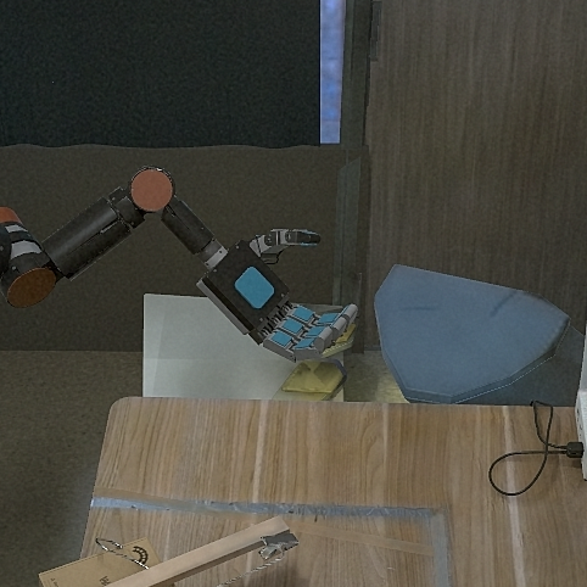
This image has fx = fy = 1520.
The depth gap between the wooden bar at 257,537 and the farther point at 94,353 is one hundred seventy-seven centimetres.
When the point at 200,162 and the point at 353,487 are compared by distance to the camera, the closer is the point at 353,487.
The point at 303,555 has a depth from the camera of one hundred ninety-five centimetres.
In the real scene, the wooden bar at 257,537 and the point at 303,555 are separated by eleven centimetres, point to point.
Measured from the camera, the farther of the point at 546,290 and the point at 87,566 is the point at 546,290.
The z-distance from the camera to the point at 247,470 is two hundred seven centimetres.
